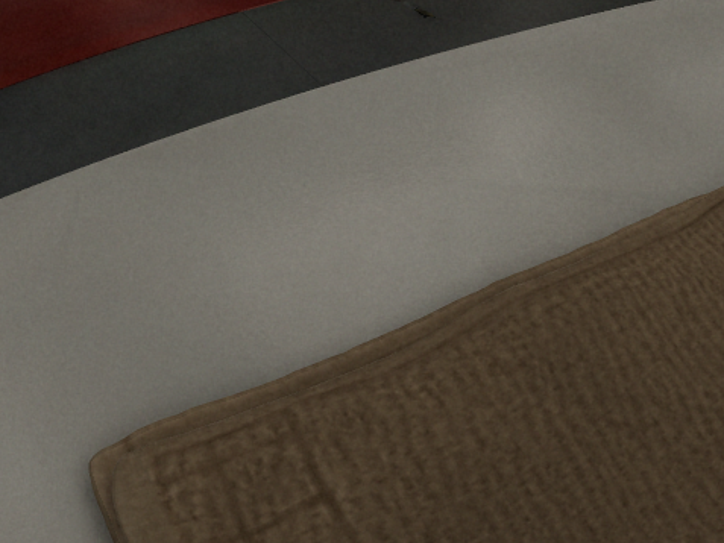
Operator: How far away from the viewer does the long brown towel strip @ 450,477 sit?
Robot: 23.4 centimetres
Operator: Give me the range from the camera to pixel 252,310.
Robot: 29.1 centimetres
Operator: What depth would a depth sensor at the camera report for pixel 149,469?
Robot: 22.5 centimetres
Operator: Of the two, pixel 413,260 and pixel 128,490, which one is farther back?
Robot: pixel 413,260
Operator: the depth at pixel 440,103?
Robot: 39.4 centimetres
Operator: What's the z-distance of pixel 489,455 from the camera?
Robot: 24.0 centimetres
